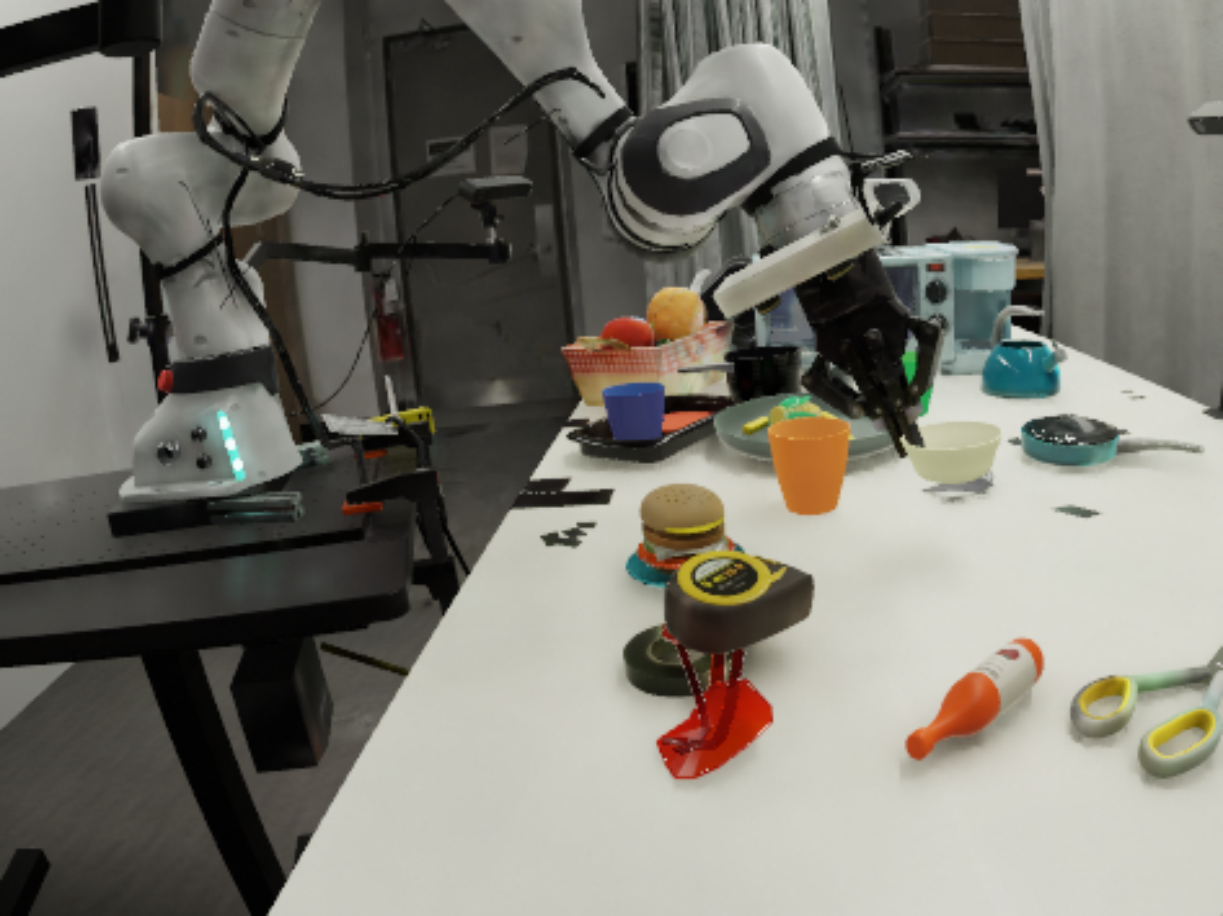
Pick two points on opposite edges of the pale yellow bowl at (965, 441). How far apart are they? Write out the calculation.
Physical span ≈ 7.0 cm
Edge pixels: (905, 452), (994, 452)
Span in the image = 994 - 905 = 89 px
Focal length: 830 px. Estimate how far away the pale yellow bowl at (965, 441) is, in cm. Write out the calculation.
Depth = focal length * physical span / span in the image = 830 * 7.0 / 89 = 65.3 cm
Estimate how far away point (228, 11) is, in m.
0.641
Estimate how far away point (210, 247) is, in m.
0.741
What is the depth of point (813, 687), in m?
0.490
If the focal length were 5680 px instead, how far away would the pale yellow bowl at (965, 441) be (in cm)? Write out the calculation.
Depth = focal length * physical span / span in the image = 5680 * 7.0 / 89 = 446.7 cm
